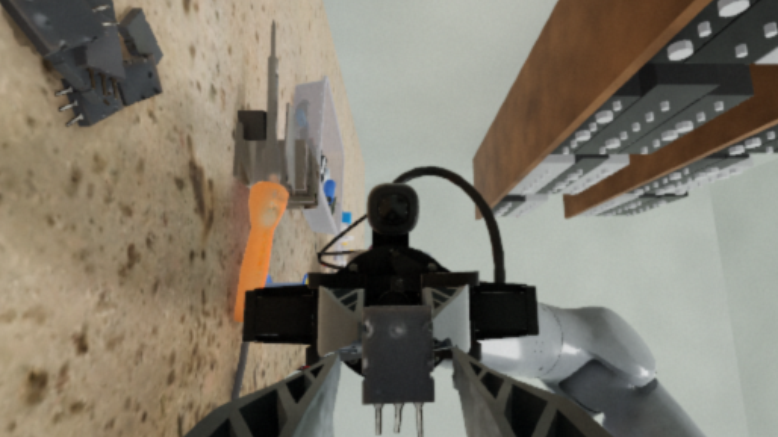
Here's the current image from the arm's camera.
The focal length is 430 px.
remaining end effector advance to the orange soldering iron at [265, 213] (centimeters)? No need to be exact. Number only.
24

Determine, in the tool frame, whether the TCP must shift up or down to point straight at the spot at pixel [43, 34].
up

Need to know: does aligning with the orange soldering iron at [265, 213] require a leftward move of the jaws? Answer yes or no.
yes

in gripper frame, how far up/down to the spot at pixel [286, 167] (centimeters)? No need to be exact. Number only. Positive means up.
5

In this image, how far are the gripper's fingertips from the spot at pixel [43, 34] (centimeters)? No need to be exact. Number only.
17

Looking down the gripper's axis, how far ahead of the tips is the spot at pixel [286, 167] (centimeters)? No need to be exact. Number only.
24

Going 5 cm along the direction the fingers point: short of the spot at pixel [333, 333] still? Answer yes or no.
no

